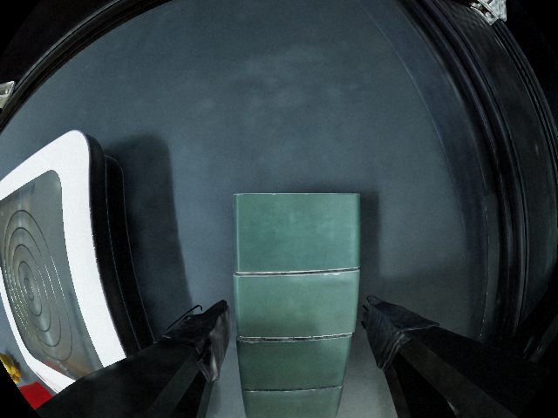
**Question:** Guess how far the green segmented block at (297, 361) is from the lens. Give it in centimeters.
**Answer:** Roughly 5.7 centimeters.

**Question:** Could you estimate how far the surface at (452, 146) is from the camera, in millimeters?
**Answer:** Roughly 99 millimeters.

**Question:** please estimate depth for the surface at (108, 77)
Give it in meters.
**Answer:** Roughly 0.096 meters.

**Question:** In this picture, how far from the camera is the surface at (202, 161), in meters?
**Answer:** Roughly 0.095 meters.

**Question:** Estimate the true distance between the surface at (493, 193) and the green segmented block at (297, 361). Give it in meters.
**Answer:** Roughly 0.157 meters.

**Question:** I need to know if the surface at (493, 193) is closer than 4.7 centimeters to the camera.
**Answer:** No.

